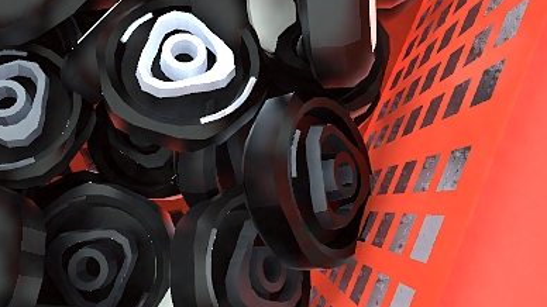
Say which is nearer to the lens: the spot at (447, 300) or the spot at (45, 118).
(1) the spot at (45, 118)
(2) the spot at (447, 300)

(2) the spot at (447, 300)

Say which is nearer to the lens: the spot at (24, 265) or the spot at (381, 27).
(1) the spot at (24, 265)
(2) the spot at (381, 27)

(1) the spot at (24, 265)

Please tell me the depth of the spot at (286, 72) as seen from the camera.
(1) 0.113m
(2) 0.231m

(1) 0.113m

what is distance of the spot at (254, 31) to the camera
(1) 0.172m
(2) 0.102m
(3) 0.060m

(2) 0.102m

